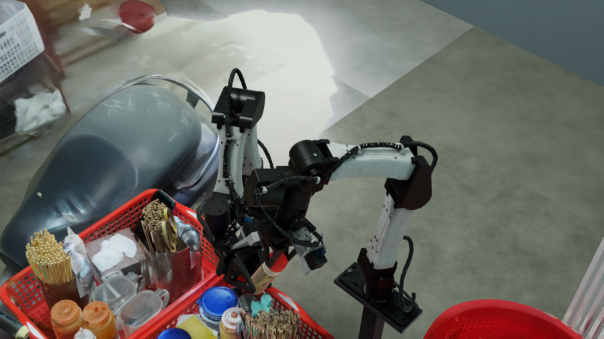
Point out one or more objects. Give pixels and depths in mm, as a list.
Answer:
- napkin [106, 262]: 1736 mm
- pale chopsticks [46, 266]: 1544 mm
- gold handled scissors [175, 239]: 1678 mm
- round red basket [542, 323]: 1846 mm

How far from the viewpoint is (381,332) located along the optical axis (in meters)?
1.854

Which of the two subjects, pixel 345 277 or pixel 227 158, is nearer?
pixel 227 158

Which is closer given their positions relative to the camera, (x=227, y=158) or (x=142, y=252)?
(x=227, y=158)

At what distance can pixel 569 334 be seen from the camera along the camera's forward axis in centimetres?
181.8

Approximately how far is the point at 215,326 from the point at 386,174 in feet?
1.783

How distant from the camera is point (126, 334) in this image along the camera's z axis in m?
1.666

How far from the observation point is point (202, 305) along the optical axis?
5.375 feet

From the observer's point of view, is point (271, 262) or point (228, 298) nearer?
point (271, 262)

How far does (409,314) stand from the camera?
1.700 meters

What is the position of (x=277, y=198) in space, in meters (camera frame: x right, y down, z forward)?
(-0.045, 0.055, 1.356)

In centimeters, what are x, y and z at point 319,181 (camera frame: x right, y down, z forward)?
(3.1, 2.2, 130.7)

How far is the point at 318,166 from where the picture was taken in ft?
4.343

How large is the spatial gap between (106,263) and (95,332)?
0.701 feet

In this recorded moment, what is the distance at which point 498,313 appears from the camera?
6.096 feet

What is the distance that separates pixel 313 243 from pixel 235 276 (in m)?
0.300

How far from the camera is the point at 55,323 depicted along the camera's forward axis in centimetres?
155.9

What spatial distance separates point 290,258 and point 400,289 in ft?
0.917
